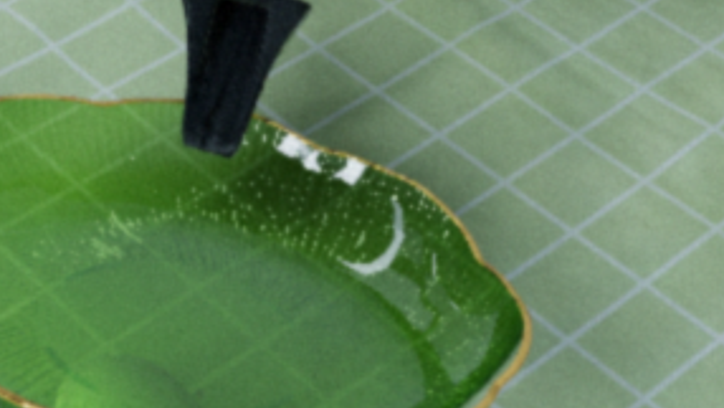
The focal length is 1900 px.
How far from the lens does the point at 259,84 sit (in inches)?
30.86

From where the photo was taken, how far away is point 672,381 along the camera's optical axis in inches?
29.89

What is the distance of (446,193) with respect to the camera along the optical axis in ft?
2.707

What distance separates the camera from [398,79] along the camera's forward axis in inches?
34.51

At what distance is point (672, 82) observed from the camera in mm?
887

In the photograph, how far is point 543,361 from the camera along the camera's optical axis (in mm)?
761

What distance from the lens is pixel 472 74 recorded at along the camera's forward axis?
88.1 cm

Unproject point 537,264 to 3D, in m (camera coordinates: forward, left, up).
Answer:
(0.799, -0.073, -0.025)

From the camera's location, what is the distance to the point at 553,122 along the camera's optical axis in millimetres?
862

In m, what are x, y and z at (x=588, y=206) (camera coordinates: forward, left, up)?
(0.826, -0.097, -0.001)

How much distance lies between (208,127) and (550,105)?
0.171m

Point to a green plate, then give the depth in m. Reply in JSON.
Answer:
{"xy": [239, 338], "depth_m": 0.709}
